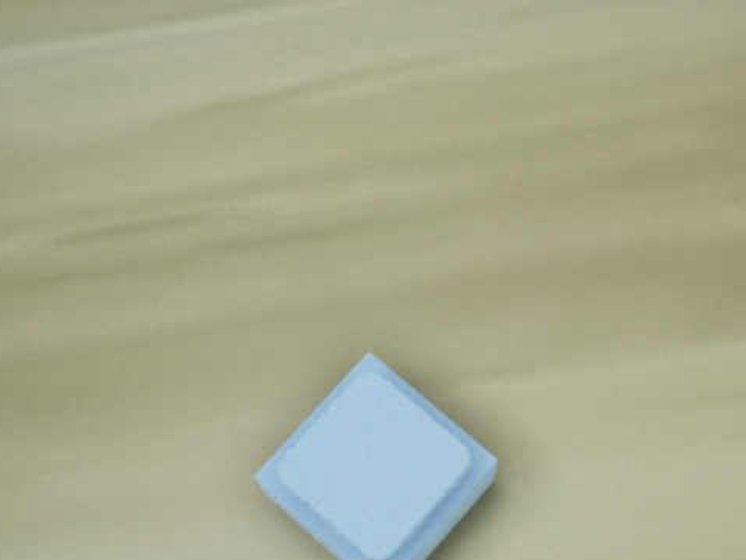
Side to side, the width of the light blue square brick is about 1.3 inches.
